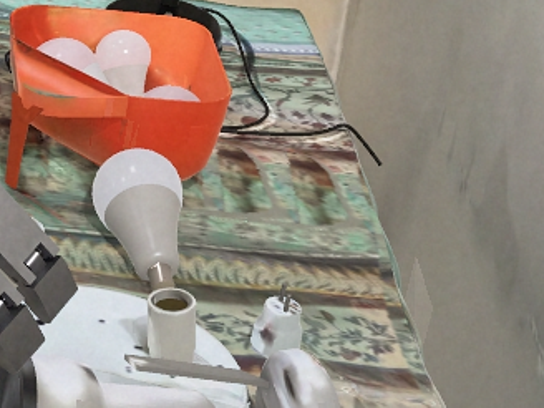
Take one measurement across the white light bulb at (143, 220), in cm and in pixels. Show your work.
Physical span ≈ 7.4 cm
Edges: (101, 220), (178, 220)
Span in pixels = 178 - 101 = 77 px
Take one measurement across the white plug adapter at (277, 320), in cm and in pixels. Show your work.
Physical span ≈ 4.0 cm
Edges: (255, 320), (300, 320)
Span in pixels = 300 - 255 = 45 px
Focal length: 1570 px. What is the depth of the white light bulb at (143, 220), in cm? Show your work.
Depth = focal length * physical span / span in pixels = 1570 * 7.4 / 77 = 150.9 cm
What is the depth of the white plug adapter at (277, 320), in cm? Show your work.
Depth = focal length * physical span / span in pixels = 1570 * 4.0 / 45 = 139.6 cm
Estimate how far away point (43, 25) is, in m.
1.692
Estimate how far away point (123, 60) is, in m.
1.652
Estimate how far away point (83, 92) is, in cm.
151.0
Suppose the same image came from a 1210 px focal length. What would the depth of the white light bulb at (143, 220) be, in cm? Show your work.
Depth = focal length * physical span / span in pixels = 1210 * 7.4 / 77 = 116.3 cm
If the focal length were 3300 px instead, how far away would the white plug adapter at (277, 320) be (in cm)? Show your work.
Depth = focal length * physical span / span in pixels = 3300 * 4.0 / 45 = 293.3 cm
